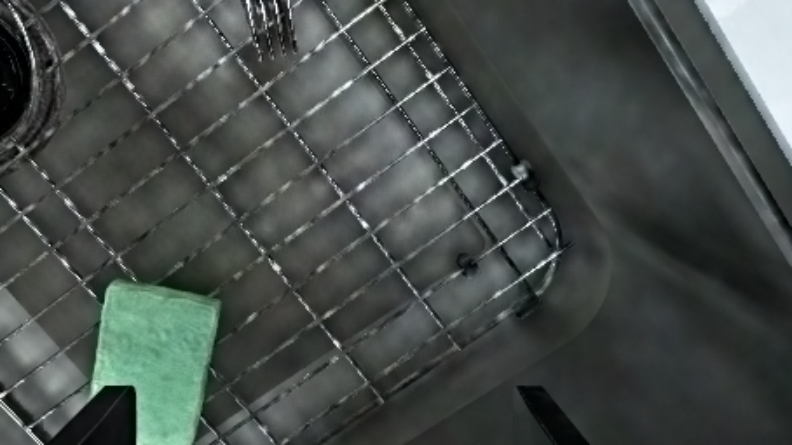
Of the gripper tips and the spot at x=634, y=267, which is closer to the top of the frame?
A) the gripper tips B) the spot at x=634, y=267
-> B)
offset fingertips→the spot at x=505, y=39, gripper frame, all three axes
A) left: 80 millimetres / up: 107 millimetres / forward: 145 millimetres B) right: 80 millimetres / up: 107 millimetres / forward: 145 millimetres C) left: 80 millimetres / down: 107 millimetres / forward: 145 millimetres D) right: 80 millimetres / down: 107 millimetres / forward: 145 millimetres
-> B)
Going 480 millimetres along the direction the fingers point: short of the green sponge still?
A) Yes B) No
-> B)
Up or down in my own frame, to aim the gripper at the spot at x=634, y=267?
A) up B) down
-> B)
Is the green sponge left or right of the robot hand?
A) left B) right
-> A)
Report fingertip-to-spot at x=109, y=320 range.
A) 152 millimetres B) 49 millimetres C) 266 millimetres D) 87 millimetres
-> C)
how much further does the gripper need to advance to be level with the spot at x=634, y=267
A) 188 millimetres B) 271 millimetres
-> A)
